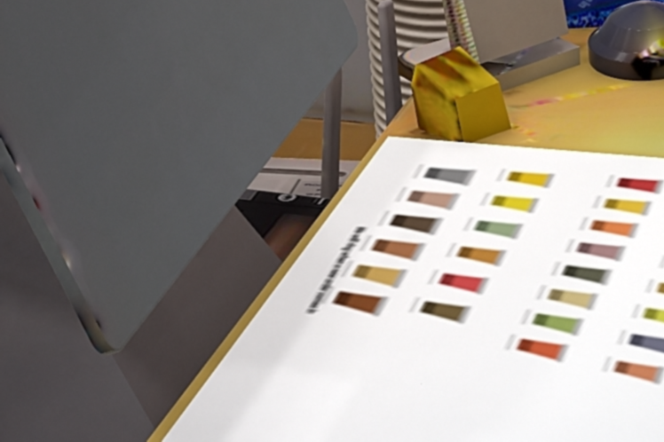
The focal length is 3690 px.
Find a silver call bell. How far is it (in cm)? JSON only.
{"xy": [632, 48], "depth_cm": 226.0}
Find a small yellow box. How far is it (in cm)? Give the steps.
Pixel: (442, 104)
Edges: (414, 108), (499, 85)
Apparent span = √((499 - 414)² + (108 - 85)²) = 88 px
Real span ≈ 5.3 cm
Depth = focal length · real span / apparent span = 3690 · 5.3 / 88 = 222.2 cm
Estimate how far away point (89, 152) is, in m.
1.81
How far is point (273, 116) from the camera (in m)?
1.99
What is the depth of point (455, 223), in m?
2.10
